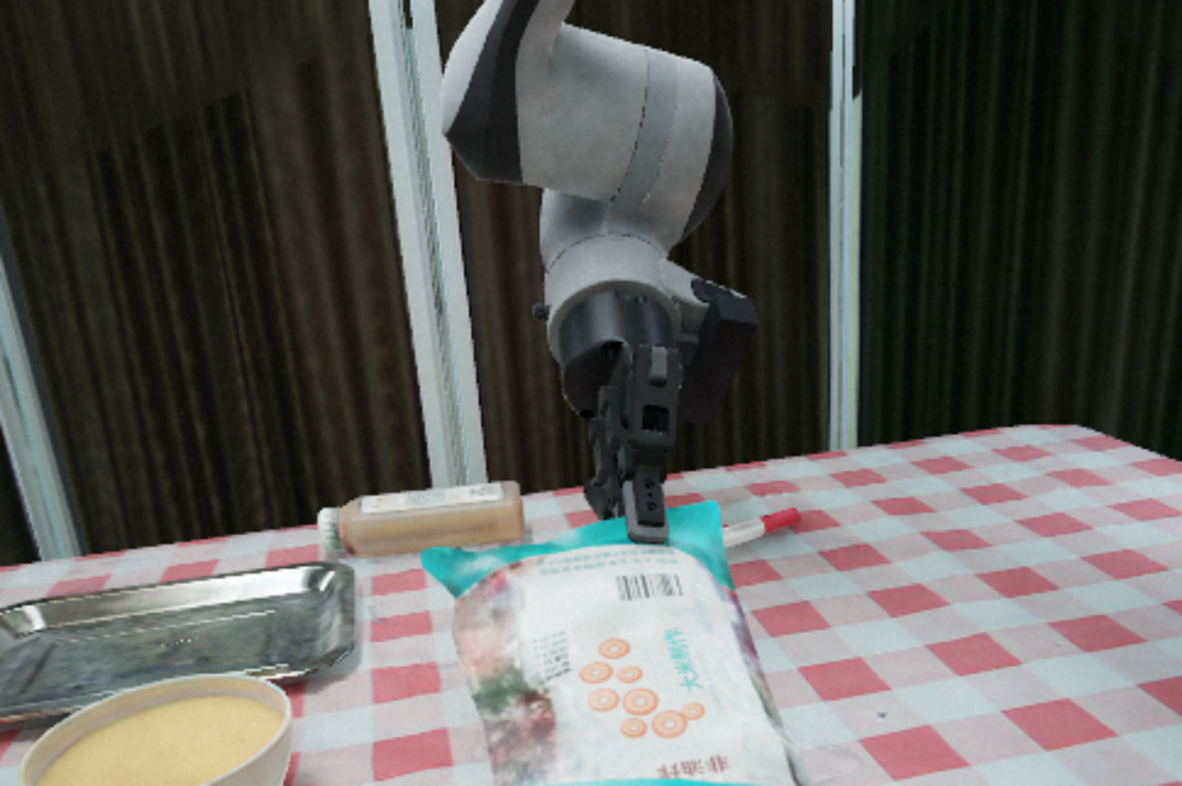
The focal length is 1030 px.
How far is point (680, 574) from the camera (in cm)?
54.1
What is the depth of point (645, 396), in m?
0.563
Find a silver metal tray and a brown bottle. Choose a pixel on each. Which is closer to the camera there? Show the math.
Silver metal tray: at (37, 670), depth ~ 66.2 cm
Brown bottle: at (382, 518), depth ~ 79.9 cm
Comparison: 66.2 < 79.9
Closer to the camera: silver metal tray
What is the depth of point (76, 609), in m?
0.731
